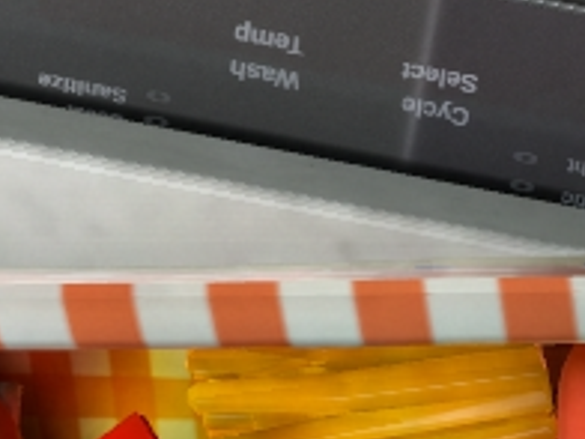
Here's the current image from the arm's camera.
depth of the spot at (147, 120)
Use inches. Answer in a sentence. Seen from the camera, the spot at (147, 120) lies at a depth of 11.1 inches.
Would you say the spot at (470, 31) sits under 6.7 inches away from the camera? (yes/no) no
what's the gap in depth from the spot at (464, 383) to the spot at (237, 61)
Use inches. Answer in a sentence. Relative to the camera, the spot at (237, 61) is deeper than the spot at (464, 383) by 3.4 inches.
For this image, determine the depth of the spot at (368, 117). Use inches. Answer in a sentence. The range from the camera to the spot at (368, 117) is 10.8 inches.
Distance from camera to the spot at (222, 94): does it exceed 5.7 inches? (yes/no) yes
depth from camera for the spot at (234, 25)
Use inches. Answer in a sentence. Looking through the camera, the spot at (234, 25) is about 10.8 inches away.
